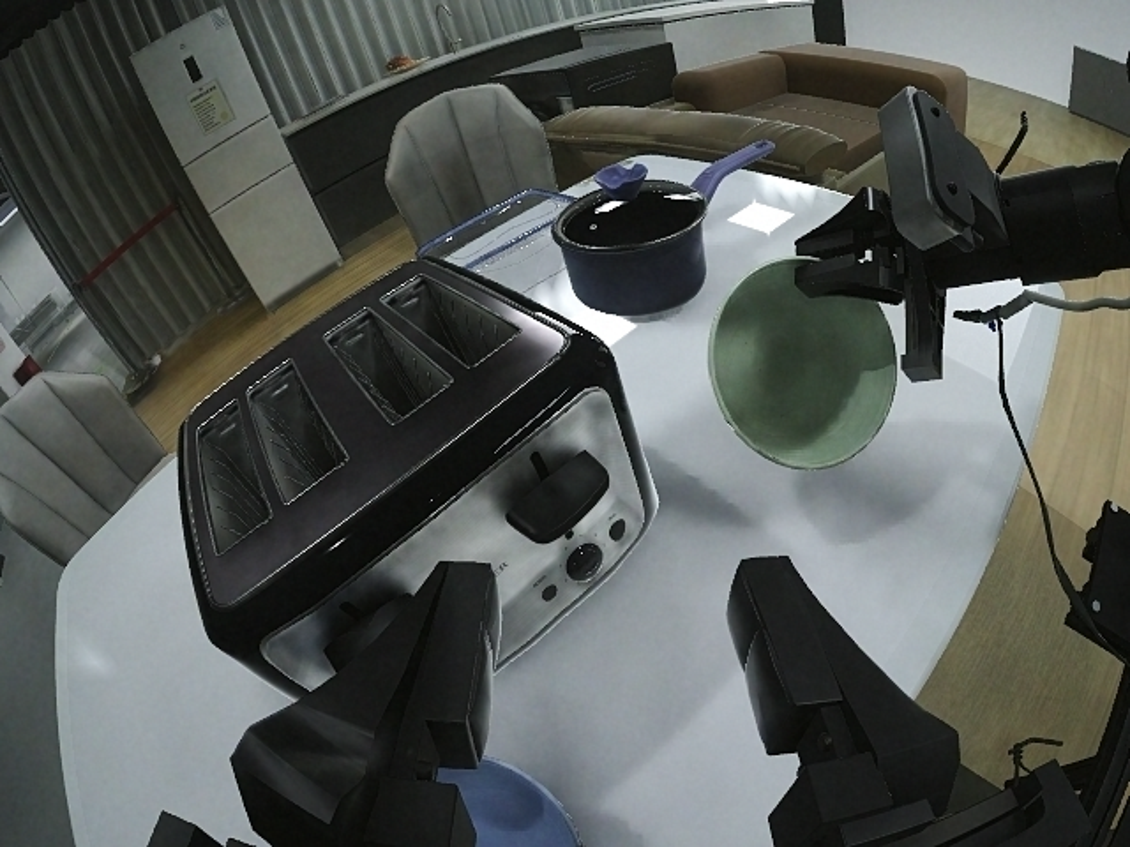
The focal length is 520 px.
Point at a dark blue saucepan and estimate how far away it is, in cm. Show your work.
Location: (592, 284)
Opposite edges: (567, 272), (706, 267)
Span in the image = sqrt((706 - 567)**2 + (272 - 267)**2) = 139 px
Actual span ~ 14.9 cm
Depth = focal length * actual span / span in the image = 520 * 14.9 / 139 = 55.7 cm
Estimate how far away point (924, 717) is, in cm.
6.6
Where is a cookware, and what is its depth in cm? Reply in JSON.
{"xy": [608, 224], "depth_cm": 48.3}
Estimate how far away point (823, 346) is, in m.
0.33
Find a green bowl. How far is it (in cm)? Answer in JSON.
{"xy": [765, 329], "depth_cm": 33.3}
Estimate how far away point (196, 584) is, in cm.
19.8
